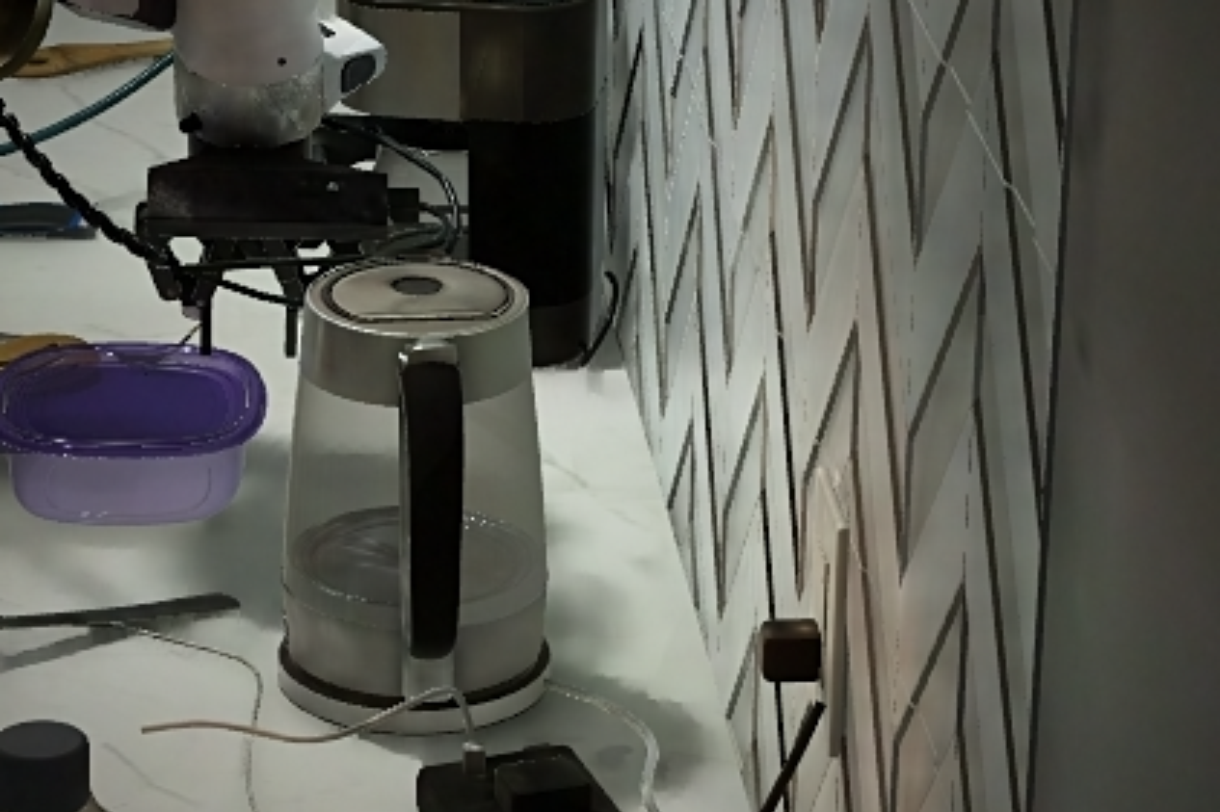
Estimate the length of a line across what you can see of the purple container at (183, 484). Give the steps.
Physical span ≈ 13.7 cm
Edges: (14, 493), (239, 482)
Apparent span = √((239 − 14)² + (493 − 482)²) = 225 px
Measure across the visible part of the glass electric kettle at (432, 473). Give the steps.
Physical span ≈ 14.1 cm
Edges: (289, 473), (540, 473)
Apparent span = 540 − 289 = 251 px
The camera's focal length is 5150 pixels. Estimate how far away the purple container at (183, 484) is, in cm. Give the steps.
Depth = focal length × physical span ÷ apparent span = 5150 × 13.7 ÷ 225 = 313.6 cm
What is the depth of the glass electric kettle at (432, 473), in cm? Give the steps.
Depth = focal length × physical span ÷ apparent span = 5150 × 14.1 ÷ 251 = 289.3 cm
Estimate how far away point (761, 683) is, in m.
2.764
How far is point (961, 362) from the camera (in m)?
2.133
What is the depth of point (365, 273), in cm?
290.4
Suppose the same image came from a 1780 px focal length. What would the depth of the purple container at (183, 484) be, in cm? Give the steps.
Depth = focal length × physical span ÷ apparent span = 1780 × 13.7 ÷ 225 = 108.4 cm
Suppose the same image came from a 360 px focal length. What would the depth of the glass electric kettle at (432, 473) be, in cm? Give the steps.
Depth = focal length × physical span ÷ apparent span = 360 × 14.1 ÷ 251 = 20.2 cm
